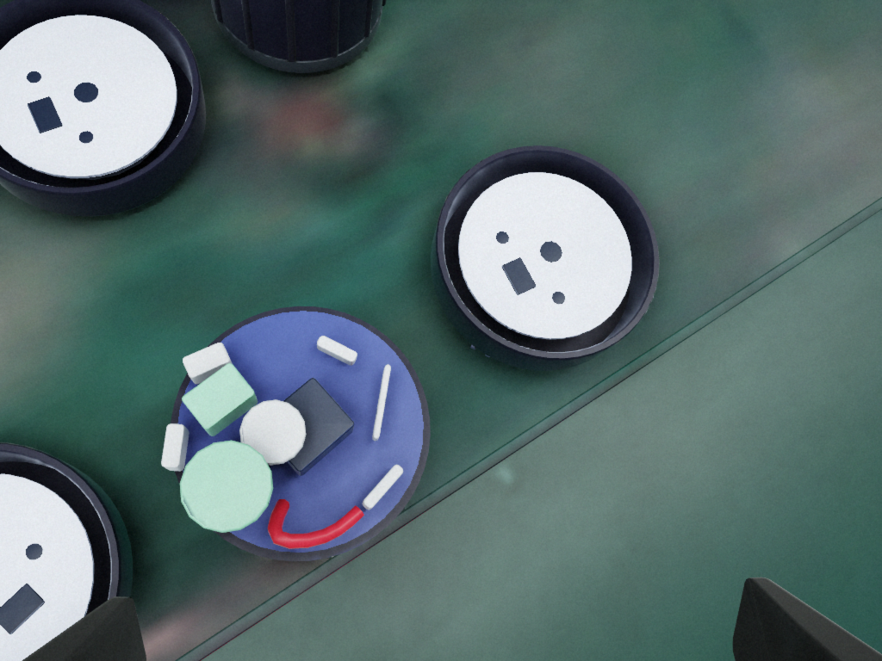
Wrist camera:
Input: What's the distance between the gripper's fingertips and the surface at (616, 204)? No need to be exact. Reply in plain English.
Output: The gap is 0.16 meters.
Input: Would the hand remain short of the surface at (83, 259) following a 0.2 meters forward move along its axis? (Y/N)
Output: N.
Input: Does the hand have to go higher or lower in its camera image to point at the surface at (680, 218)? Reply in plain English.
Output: Move the hand up.
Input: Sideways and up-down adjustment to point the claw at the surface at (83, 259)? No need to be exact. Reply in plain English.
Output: Move the gripper 0.10 meters to the left and 0.01 meters up.
